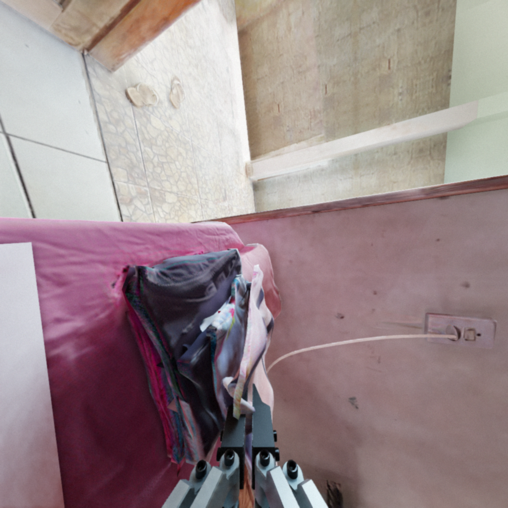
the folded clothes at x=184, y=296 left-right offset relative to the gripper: 7.0 cm to the left
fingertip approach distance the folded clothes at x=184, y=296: 1.1 cm
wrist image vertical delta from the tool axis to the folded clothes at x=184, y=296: 7.8 cm up
